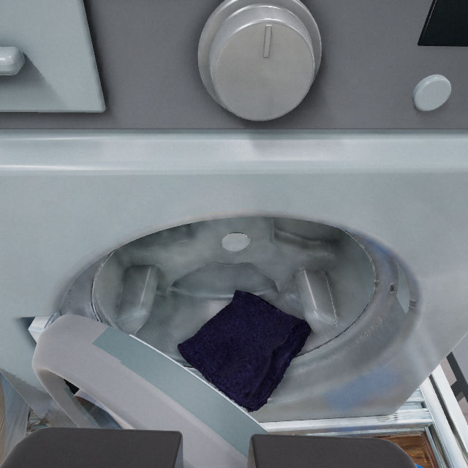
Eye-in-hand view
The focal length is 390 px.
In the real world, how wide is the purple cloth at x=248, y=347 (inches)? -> about 3.8 inches
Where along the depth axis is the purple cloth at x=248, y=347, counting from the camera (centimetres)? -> about 40.7 centimetres
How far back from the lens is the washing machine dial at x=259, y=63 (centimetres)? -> about 14.4 centimetres
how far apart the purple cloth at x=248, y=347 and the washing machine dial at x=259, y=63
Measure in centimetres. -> about 31.9 centimetres
